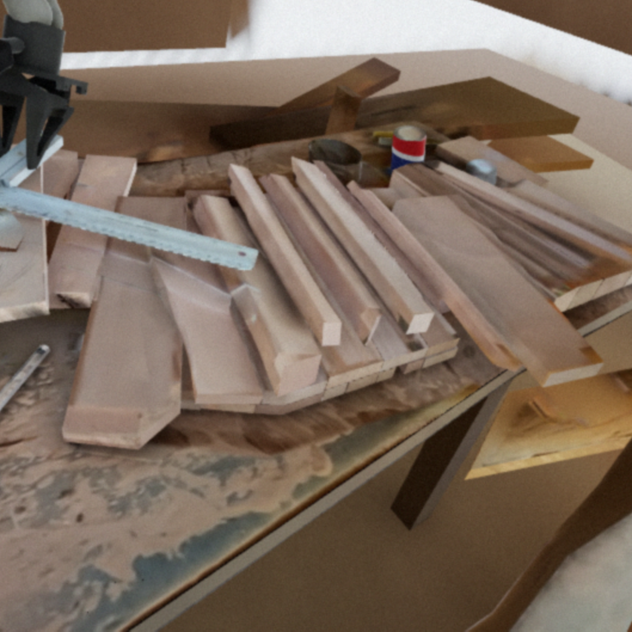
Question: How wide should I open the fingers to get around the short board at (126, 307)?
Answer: 9.4 centimetres

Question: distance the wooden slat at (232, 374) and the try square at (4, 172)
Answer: 31.4 centimetres

